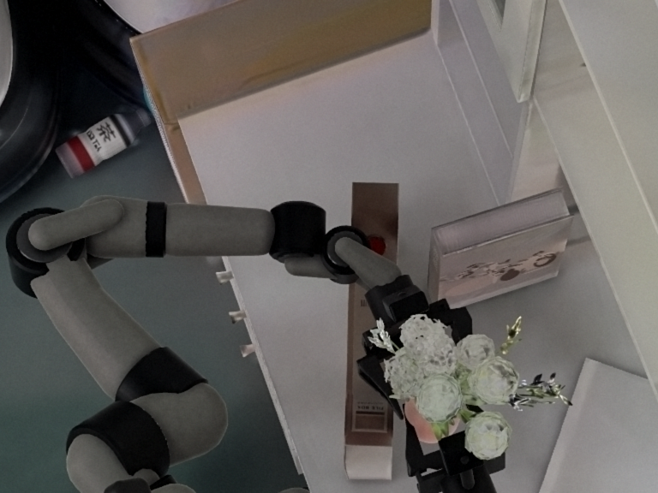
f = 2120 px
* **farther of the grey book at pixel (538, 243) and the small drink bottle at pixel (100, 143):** the small drink bottle
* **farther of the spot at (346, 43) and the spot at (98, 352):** the spot at (346, 43)
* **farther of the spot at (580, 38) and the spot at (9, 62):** the spot at (9, 62)
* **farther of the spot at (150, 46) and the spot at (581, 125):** the spot at (150, 46)
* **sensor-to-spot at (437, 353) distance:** 2.18 meters
